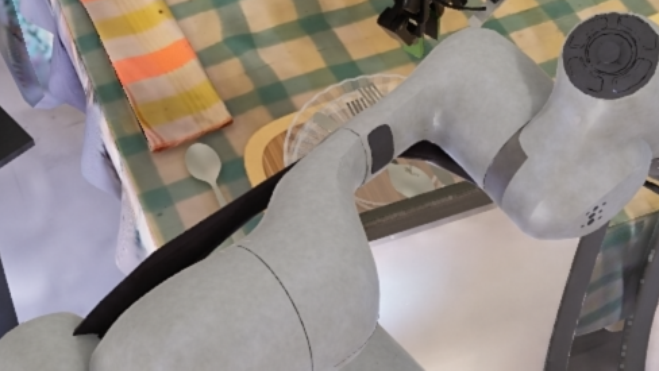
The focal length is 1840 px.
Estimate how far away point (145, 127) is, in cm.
216.6
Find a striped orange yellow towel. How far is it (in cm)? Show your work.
Pixel: (172, 73)
Endpoints: (109, 60), (179, 27)
Apparent size = sqrt((179 - 109)^2 + (60 - 27)^2) = 77 px
True size: about 9.9 cm
Depth = focal length * true size / apparent size = 1840 * 9.9 / 77 = 236.6 cm
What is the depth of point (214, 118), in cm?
217.2
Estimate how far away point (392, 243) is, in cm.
175.8
